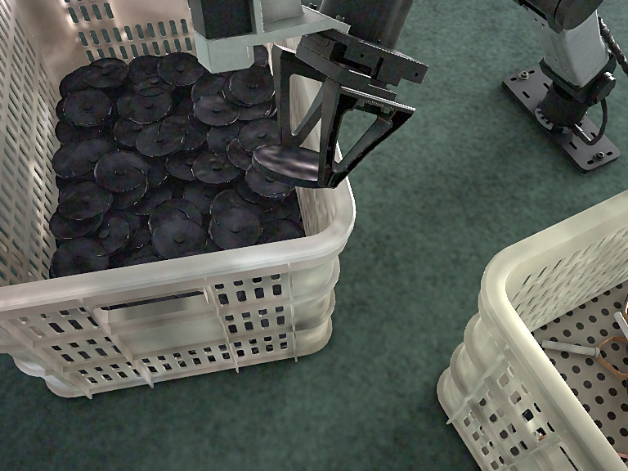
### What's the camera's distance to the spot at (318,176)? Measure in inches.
16.1 in

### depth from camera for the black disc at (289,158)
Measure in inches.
17.4 in

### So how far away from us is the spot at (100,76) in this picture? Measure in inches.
34.5 in

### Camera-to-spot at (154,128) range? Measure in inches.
32.5 in

